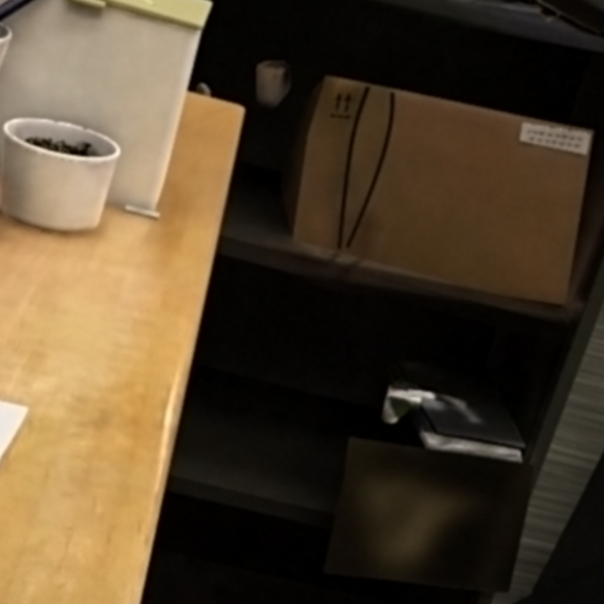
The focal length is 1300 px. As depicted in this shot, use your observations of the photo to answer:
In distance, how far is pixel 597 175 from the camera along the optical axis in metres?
1.864

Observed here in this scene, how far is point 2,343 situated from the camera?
739mm

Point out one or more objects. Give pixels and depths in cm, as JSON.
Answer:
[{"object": "small white cup", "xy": [64, 170], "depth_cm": 89.9}]

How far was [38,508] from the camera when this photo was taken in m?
0.593

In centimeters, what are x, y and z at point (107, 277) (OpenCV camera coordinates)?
(-12.8, -1.6, 86.9)

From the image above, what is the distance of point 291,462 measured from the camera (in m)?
2.029

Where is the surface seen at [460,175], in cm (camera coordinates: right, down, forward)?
(22.0, -17.5, 179.4)

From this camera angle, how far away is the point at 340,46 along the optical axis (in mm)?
2100

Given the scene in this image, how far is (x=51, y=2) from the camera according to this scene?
94.8cm

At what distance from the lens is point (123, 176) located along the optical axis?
0.996 meters

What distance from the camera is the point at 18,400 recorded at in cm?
68.2
